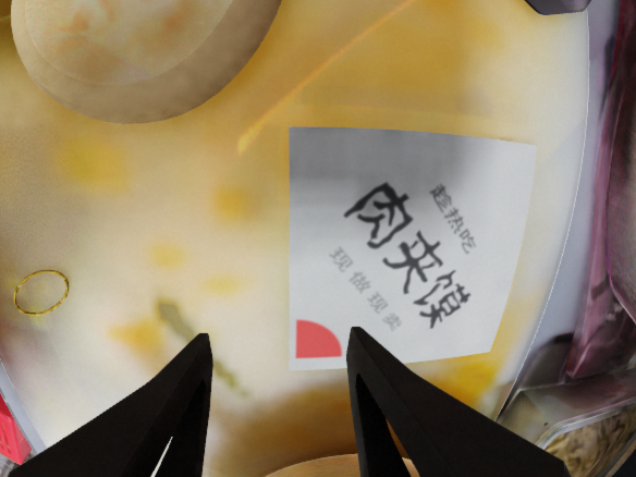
For a straight-on approach to the round pale flatbread, shift the end effector 6.2 centimeters left and 11.1 centimeters up.
With the gripper as reference, the white paper bag near 435,288 sits to the right.
From the lens, the round pale flatbread is about 9.1 centimeters away.
Relative to the jaws, the side-to-side position of the point at 221,46 is 1.9 centimeters left.
